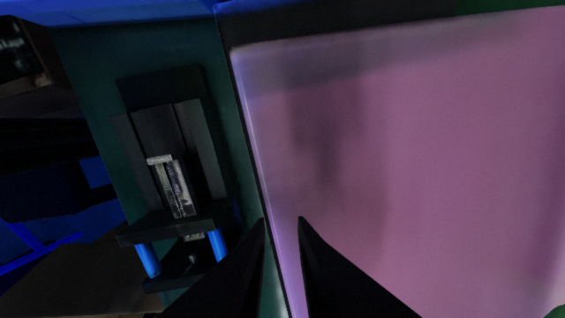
I want the depth gap: how far behind the black clamp fixture at pixel (184, 195) is point (120, 309)? No need to be exact.
26 centimeters
For my depth test, please say which of point (159, 2) and point (21, 169) is the farther object.
point (21, 169)
Which is nearer to the camera, would you say: point (482, 9) or point (87, 178)?
point (482, 9)
Depth comparison between point (415, 280) and point (353, 230): which is farther?
point (415, 280)
Give the 3D distance separating point (120, 309) and the black clamp fixture at pixel (184, 195). No need to be exact.
55 centimeters
